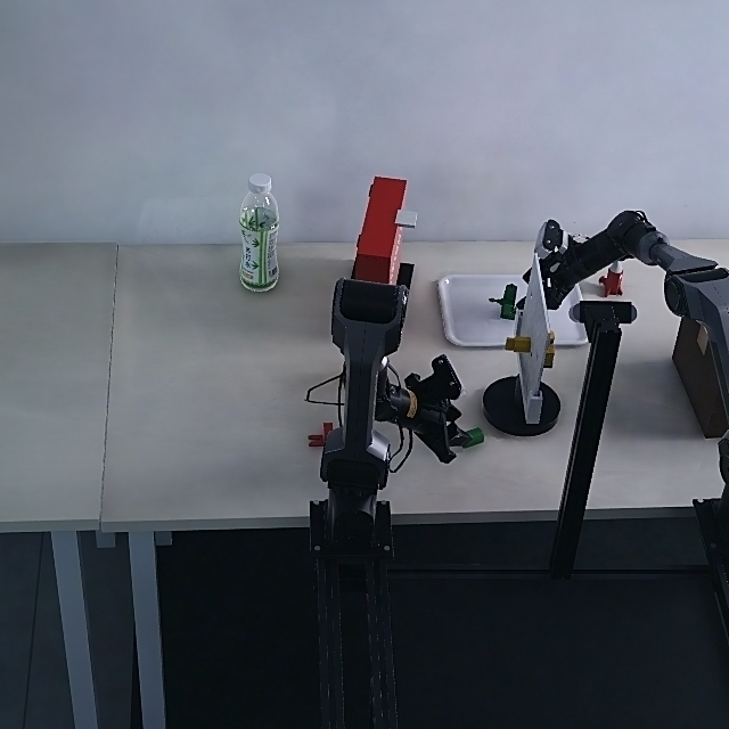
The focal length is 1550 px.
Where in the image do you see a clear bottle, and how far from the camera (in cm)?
(252,222), 269.6 cm

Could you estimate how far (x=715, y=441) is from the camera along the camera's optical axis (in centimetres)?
256.5

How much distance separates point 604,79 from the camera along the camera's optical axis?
8.967 feet

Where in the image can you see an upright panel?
(535, 318)

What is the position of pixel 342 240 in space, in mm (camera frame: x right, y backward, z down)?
(-42, -2923, -233)

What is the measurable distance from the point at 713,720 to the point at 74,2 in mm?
1509

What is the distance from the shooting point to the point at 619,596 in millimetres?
2317

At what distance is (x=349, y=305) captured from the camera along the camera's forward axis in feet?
6.78

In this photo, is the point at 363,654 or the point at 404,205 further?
the point at 363,654

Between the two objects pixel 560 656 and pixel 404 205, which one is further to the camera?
pixel 404 205

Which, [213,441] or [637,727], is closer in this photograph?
[637,727]

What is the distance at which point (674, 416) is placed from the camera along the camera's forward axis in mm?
2607

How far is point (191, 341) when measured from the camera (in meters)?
2.69

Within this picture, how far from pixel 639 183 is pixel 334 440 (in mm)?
978

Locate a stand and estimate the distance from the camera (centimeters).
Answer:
[498, 398], 259.0 centimeters

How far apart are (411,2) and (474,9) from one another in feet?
0.35

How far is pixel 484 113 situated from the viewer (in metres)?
2.76

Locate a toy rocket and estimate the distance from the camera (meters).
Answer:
(615, 287), 2.833 meters

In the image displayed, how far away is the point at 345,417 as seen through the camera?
7.100 ft

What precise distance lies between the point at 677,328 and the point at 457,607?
2.554ft

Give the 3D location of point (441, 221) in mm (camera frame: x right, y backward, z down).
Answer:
(145, -2911, -269)

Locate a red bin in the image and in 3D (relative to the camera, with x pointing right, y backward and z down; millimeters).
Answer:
[381, 244], at (28, -2605, -202)
